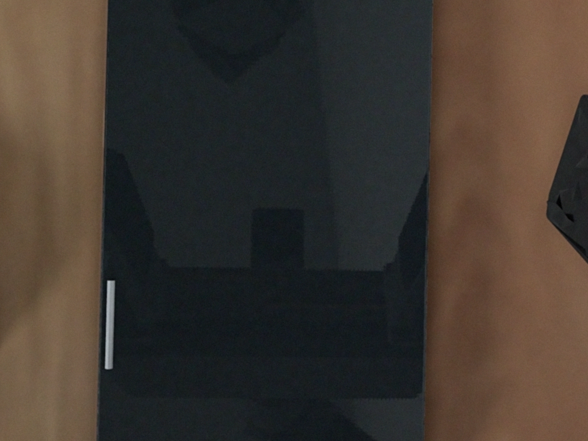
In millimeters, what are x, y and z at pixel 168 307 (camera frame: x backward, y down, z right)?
(-123, 20, -29)

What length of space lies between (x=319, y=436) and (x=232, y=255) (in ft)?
0.153

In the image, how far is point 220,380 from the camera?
4.85 inches

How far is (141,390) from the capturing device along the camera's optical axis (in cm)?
12.3

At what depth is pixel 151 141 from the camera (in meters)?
0.124

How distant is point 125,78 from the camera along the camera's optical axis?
12.4 cm

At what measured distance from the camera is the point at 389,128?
0.125 metres

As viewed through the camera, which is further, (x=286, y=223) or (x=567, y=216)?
(x=286, y=223)

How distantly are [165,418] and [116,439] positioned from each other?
0.012 metres

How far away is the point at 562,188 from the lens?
0.289ft

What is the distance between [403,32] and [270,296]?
7.0 cm

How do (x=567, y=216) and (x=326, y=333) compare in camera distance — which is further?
(x=326, y=333)

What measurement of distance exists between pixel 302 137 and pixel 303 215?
0.059 ft

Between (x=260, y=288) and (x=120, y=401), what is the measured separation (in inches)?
1.62

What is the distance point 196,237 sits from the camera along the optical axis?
124 millimetres

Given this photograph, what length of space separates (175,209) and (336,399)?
5.8 centimetres

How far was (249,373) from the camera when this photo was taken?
0.405 feet

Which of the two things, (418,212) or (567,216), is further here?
(418,212)

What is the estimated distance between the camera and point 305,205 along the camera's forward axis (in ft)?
0.408

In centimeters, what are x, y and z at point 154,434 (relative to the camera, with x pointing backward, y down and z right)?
(-12.3, 4.9, -3.2)

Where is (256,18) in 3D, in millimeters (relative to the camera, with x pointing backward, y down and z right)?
(-125, -47, -9)
